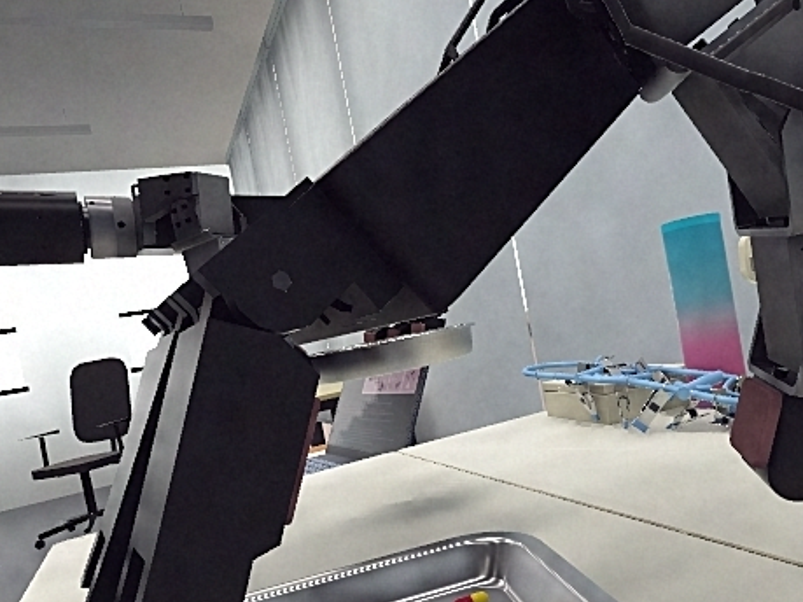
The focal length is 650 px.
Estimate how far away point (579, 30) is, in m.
0.167
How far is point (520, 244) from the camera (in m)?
2.027
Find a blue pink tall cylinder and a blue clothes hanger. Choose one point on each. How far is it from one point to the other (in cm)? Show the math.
Blue pink tall cylinder: at (702, 333), depth ~ 75.4 cm
Blue clothes hanger: at (658, 398), depth ~ 69.1 cm
Offset in the image plane ~ 9.8 cm
Depth offset = 75.4 - 69.1 = 6.3 cm
Distance = sqrt(offset in the image plane**2 + depth offset**2) = sqrt(9.8**2 + 6.3**2) = 11.7 cm
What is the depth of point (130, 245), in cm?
47.0
